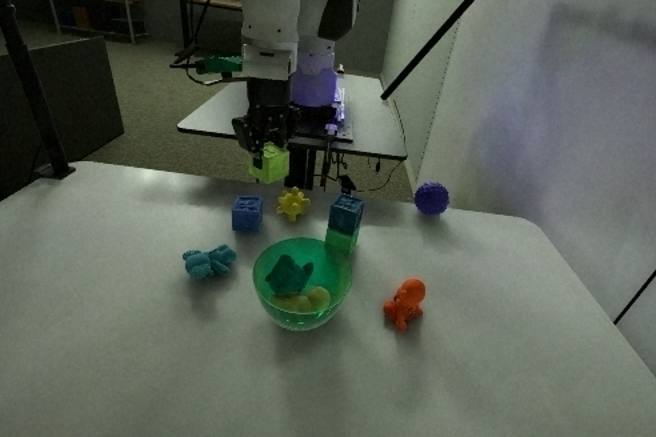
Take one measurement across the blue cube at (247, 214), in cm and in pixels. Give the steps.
True span: about 7.5 cm
Opposite edges: (247, 195), (247, 231)
Apparent span = 231 - 195 = 36 px
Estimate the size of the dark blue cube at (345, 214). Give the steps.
True span: about 7.4 cm
Opposite edges: (340, 231), (351, 196)
Apparent span = sqrt((351 - 340)^2 + (231 - 196)^2) = 37 px
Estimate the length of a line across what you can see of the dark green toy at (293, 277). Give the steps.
True span: about 6.2 cm
Opposite edges: (273, 267), (306, 284)
Apparent span = sqrt((306 - 273)^2 + (284 - 267)^2) = 37 px
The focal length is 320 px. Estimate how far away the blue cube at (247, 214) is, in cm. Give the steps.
Depth = focal length * true span / apparent span = 320 * 7.5 / 36 = 66.7 cm
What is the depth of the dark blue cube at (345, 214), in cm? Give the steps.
Depth = focal length * true span / apparent span = 320 * 7.4 / 37 = 64.0 cm
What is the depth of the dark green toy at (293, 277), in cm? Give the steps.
Depth = focal length * true span / apparent span = 320 * 6.2 / 37 = 53.6 cm
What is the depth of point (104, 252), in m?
0.57
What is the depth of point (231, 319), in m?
0.50
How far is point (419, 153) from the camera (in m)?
2.19
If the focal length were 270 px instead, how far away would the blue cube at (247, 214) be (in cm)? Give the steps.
Depth = focal length * true span / apparent span = 270 * 7.5 / 36 = 56.2 cm
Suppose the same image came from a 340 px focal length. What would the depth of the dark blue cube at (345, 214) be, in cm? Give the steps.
Depth = focal length * true span / apparent span = 340 * 7.4 / 37 = 68.0 cm
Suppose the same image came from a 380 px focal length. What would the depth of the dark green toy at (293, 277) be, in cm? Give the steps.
Depth = focal length * true span / apparent span = 380 * 6.2 / 37 = 63.7 cm
